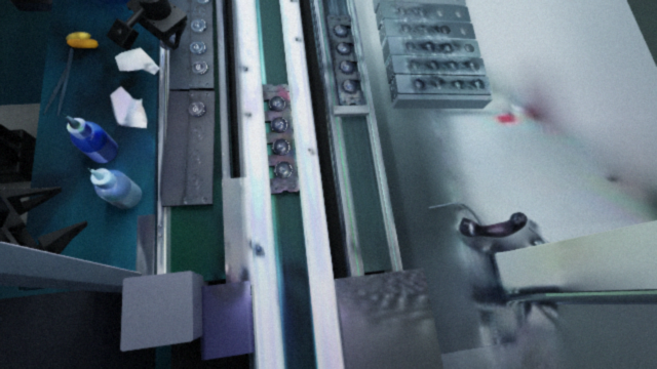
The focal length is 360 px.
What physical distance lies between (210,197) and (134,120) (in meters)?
0.248

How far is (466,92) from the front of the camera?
1118 mm

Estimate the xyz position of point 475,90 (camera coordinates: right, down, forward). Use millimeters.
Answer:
(457, -292, 1126)

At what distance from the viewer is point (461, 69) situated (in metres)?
1.144

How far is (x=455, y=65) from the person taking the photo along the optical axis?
1140mm

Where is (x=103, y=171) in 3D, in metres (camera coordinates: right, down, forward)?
(-0.394, -0.022, 0.634)

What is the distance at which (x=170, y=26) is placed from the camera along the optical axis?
0.726 metres

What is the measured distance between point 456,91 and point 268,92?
1.960ft

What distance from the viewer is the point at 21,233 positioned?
602 millimetres

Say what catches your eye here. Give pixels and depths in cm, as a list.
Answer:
- dark plate (197,177): 76.5 cm
- blue bottle (124,198): 68.8 cm

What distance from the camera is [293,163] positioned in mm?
809

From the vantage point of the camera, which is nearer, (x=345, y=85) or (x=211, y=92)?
(x=211, y=92)

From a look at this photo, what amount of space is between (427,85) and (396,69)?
106 millimetres

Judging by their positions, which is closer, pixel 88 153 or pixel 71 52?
pixel 88 153

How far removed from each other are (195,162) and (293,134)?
0.725ft

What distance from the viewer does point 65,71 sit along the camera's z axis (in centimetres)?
79.9

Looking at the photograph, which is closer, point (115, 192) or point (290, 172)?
point (115, 192)

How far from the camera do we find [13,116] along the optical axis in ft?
4.234
